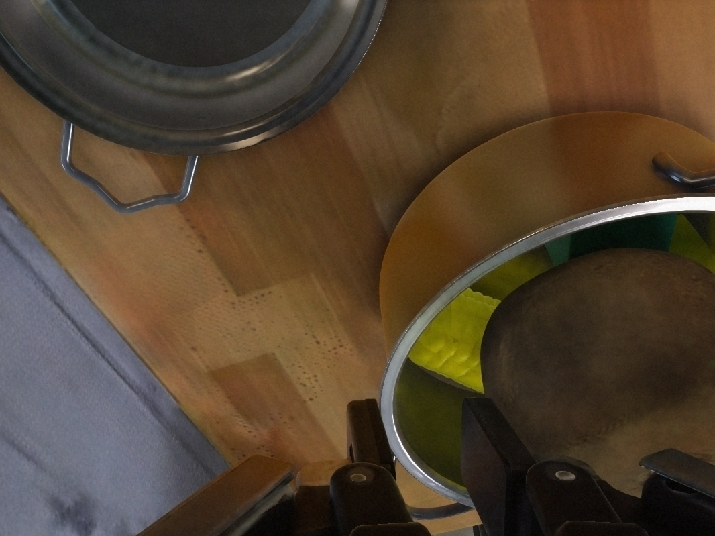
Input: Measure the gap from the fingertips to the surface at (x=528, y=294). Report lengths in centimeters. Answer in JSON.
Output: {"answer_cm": 4.9}
